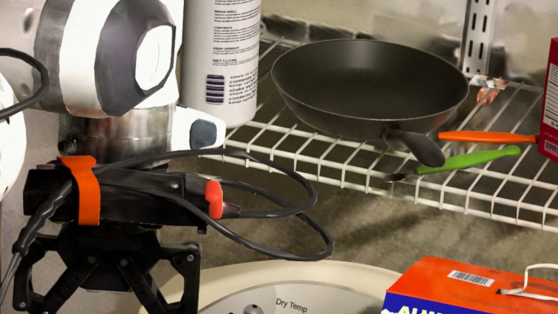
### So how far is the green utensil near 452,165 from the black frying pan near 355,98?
About 0.19 m apart.

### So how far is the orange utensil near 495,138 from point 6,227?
About 0.77 m apart.

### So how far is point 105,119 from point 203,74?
About 0.56 m apart.

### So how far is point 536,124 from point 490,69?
About 0.08 m apart.

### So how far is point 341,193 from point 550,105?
About 0.43 m apart.

